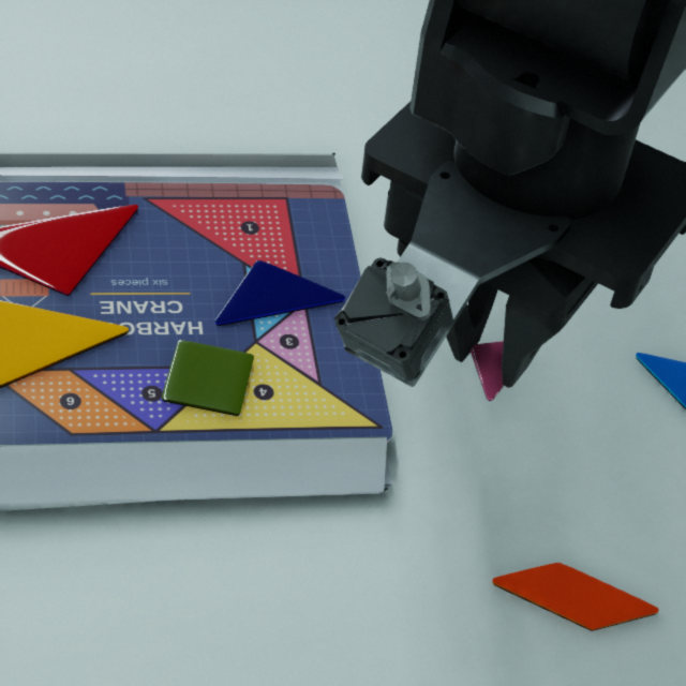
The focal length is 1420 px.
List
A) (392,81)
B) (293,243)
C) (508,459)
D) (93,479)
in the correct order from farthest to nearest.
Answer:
(392,81), (293,243), (508,459), (93,479)

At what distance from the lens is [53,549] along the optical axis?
1.729 feet

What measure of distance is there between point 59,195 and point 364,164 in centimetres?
19.1

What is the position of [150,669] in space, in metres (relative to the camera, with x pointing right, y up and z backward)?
(-0.068, -0.115, -0.499)

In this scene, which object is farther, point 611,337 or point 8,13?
point 8,13

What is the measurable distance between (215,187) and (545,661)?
254mm

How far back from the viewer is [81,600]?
0.514 meters

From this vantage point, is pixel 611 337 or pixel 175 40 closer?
pixel 611 337

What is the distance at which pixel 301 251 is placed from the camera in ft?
2.014

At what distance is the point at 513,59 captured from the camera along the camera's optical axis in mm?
428

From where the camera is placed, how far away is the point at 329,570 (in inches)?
21.00

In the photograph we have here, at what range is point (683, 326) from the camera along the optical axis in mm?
636

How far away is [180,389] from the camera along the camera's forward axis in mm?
551

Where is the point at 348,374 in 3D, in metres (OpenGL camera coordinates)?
(0.002, -0.013, -0.572)

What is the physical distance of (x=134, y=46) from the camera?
726 millimetres

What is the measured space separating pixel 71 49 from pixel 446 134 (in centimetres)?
30.5

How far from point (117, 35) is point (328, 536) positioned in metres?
0.318

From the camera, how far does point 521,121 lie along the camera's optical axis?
0.420 m

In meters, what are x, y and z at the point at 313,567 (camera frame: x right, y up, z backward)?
(-0.011, -0.084, -0.534)

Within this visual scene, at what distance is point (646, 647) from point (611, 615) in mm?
17

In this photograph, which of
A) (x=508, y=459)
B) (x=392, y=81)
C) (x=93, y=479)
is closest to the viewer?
(x=93, y=479)

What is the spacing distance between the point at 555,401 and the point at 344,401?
0.316 feet

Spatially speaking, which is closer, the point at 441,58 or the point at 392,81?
the point at 441,58
